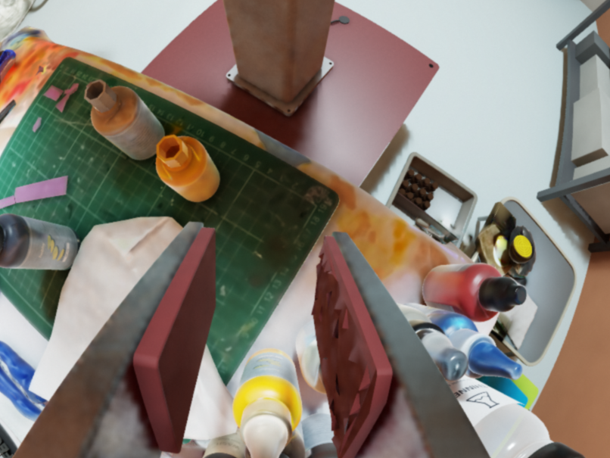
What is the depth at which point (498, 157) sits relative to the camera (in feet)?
3.352

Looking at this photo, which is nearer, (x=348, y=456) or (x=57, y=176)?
(x=348, y=456)

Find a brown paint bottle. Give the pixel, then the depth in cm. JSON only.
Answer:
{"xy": [134, 127], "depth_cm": 16.8}

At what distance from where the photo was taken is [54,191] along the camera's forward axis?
20.0 cm

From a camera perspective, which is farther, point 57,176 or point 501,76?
point 501,76

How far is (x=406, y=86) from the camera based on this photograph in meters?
0.679

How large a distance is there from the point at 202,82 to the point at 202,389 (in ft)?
2.144

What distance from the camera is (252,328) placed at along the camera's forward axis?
20.2 centimetres

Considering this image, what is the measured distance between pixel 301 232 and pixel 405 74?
0.649 meters

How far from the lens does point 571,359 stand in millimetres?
870

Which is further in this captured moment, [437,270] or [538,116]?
[538,116]

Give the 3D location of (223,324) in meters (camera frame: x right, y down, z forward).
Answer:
(-0.054, 0.063, 0.201)

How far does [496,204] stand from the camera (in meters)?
0.714

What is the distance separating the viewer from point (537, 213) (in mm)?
1010

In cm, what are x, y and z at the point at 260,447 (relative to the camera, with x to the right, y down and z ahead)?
(-1.4, 7.9, 9.5)

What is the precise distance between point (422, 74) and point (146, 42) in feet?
3.248

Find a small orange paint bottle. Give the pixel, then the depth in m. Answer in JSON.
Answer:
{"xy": [196, 179], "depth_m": 0.167}

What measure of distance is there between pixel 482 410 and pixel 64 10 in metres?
1.897

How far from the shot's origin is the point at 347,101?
66.0 centimetres
